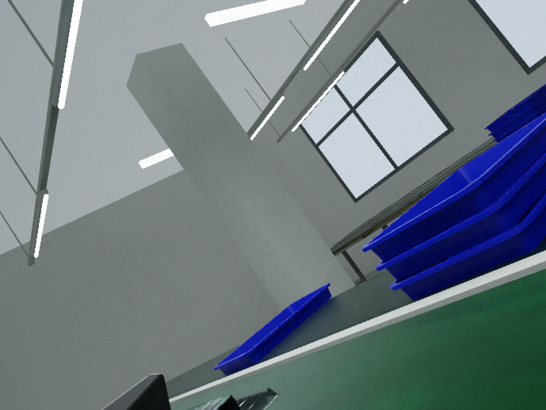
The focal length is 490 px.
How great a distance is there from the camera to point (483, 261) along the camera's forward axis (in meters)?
0.811

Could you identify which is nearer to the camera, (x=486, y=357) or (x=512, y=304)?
(x=486, y=357)

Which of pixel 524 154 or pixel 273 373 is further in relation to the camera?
pixel 273 373

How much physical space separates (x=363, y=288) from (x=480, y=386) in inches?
41.33

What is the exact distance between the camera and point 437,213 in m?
0.826

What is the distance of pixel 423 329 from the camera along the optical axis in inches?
30.95

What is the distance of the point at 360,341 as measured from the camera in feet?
3.269

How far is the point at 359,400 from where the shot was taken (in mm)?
703

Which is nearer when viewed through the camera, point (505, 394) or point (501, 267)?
point (505, 394)

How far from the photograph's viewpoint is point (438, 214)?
0.826 meters

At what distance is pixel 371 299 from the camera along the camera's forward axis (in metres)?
1.290

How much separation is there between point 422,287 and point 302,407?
31.2 cm

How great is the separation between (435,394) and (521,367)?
114 mm

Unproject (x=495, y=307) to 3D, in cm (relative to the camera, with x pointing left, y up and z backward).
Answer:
(-30.7, -14.1, -65.6)

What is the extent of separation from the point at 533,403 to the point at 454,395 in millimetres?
119

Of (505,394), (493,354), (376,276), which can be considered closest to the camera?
(505,394)

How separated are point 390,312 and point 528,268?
0.369 meters

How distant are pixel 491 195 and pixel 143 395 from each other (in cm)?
76.6

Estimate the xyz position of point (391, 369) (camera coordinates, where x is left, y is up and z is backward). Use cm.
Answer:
(-17.6, -24.3, -72.5)

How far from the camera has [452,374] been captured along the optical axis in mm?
567

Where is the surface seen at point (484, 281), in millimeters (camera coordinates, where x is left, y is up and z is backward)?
(-335, -121, -754)

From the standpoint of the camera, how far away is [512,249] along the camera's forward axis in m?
0.761

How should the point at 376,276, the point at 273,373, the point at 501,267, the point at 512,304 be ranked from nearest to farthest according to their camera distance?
1. the point at 512,304
2. the point at 501,267
3. the point at 273,373
4. the point at 376,276
